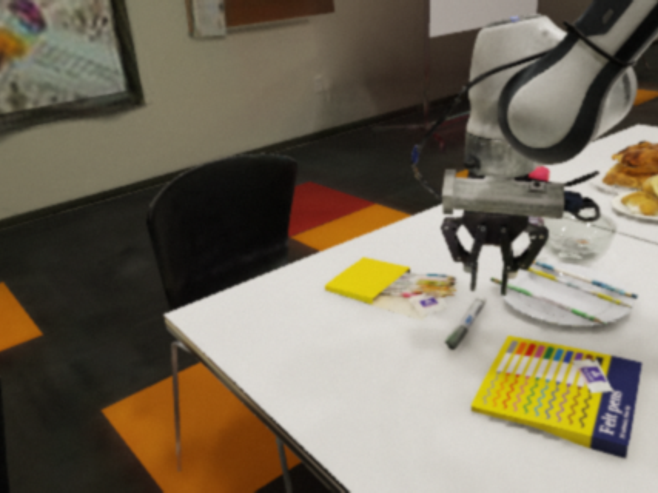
The yellow marker box @ 535,367 and the sugar packet @ 427,299 sit about 21.7 centimetres from each other.
From the lens, the clear round container @ 581,248 is about 97.5 centimetres away.
The depth at the yellow pencil holder @ 364,273 is 101.1 centimetres.
The distance between the lens and the yellow marker box @ 535,367 is 75.0 centimetres.
From the yellow pencil holder @ 364,273 to the clear round container @ 581,248 it is 35.4 centimetres.
